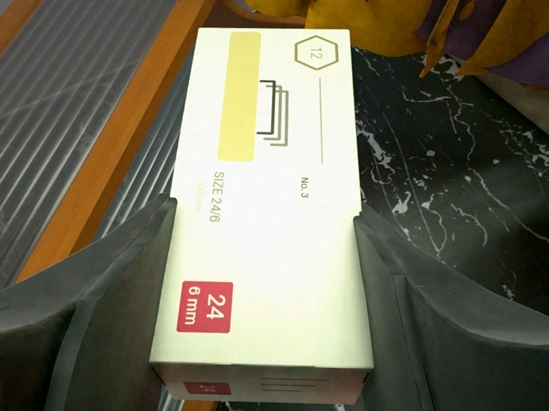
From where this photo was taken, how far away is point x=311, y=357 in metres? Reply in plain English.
Depth: 0.113 m.
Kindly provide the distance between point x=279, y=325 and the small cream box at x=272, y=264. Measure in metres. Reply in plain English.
I'd say 0.015 m.
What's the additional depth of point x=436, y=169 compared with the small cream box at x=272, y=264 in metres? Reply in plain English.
Roughly 0.281 m.
